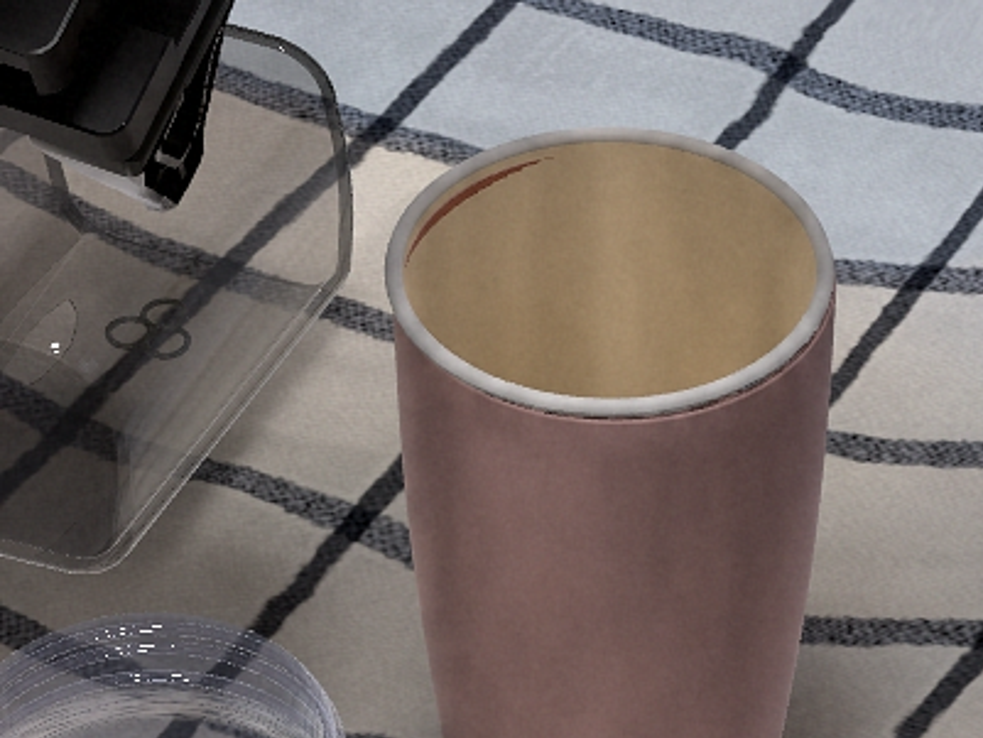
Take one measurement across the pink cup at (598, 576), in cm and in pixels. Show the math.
Real span ≈ 6.7 cm
Endpoints: (417, 594), (813, 556)
Span in pixels = √((813 − 417)² + (594 − 556)²) = 398 px
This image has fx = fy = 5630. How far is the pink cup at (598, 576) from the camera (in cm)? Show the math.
Distance = focal length × real span / span in pixels = 5630 × 6.7 / 398 = 94.8 cm
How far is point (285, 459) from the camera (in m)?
1.04
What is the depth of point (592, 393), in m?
0.98
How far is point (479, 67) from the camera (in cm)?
113.4
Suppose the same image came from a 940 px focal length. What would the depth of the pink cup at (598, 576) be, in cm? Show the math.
Distance = focal length × real span / span in pixels = 940 × 6.7 / 398 = 15.8 cm
